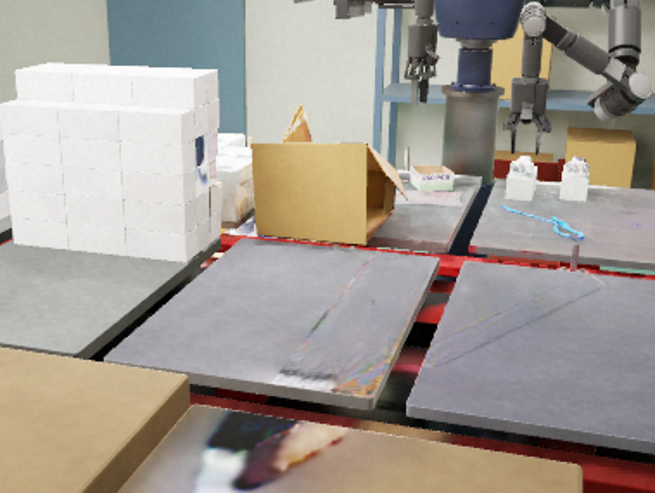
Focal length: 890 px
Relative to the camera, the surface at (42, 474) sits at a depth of 1.02 m.
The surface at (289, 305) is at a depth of 1.63 m.
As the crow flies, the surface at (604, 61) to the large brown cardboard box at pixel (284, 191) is 0.89 m.
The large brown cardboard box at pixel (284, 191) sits 1.98 m from the camera.
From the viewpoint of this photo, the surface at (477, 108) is 2.66 m away.
